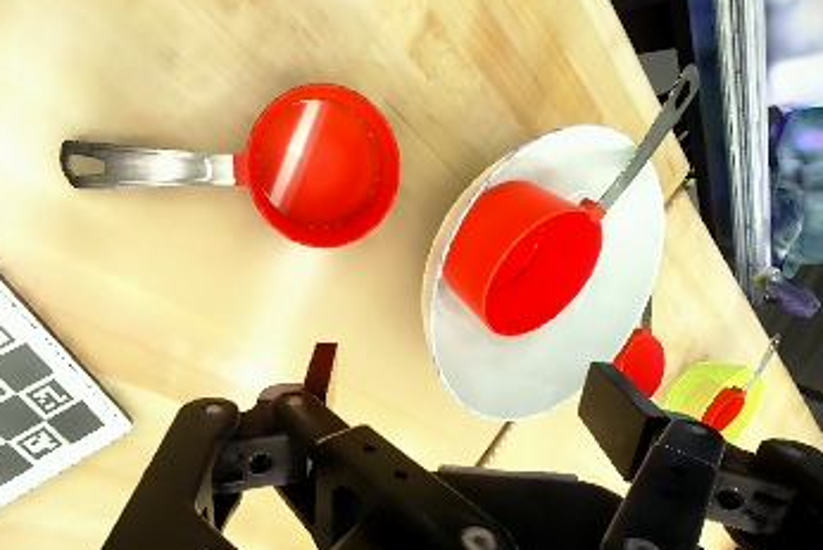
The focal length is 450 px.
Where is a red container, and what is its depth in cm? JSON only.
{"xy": [327, 153], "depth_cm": 24.0}
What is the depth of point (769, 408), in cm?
65.8
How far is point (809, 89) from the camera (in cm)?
41.2
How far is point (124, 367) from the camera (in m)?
0.25
